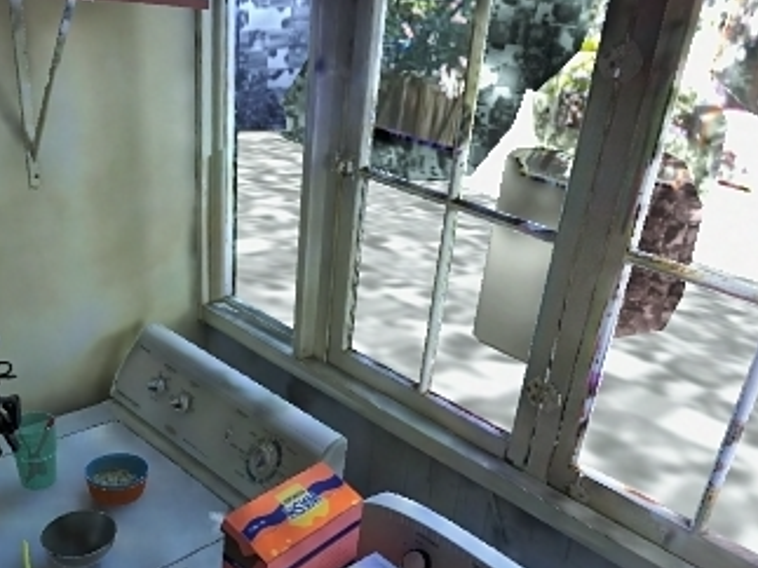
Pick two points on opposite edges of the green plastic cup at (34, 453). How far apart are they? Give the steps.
True span ~ 15.7 cm
Edge pixels: (32, 490), (38, 411)
Apparent span = sqrt((38 - 32)**2 + (490 - 411)**2) = 79 px
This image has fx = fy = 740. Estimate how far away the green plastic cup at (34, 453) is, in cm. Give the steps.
Depth = focal length * true span / apparent span = 740 * 15.7 / 79 = 147.1 cm
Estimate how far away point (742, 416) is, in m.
1.158
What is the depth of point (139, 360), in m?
1.780
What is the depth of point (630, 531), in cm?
134.9
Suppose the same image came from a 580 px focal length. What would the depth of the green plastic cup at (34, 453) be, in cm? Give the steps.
Depth = focal length * true span / apparent span = 580 * 15.7 / 79 = 115.3 cm
